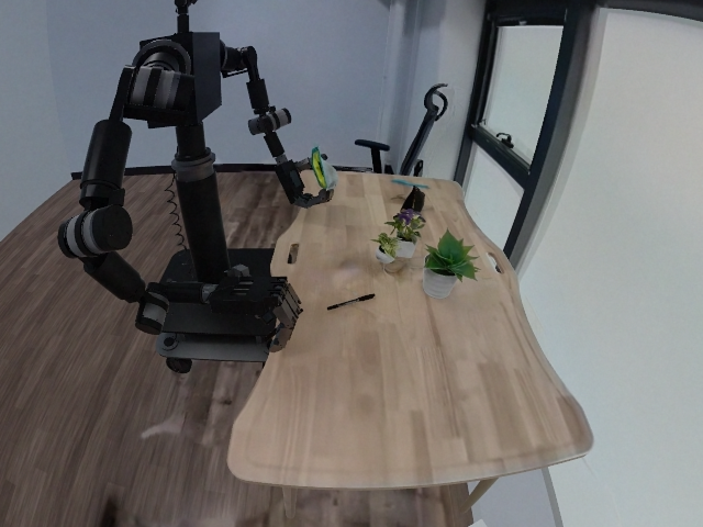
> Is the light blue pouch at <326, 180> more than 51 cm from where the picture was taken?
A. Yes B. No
A. Yes
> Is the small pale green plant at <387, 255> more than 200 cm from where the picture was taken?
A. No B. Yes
A. No
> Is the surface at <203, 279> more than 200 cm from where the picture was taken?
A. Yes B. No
B. No
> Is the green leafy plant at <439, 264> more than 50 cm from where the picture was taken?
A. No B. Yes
B. Yes
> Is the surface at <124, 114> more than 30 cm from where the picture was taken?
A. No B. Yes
B. Yes
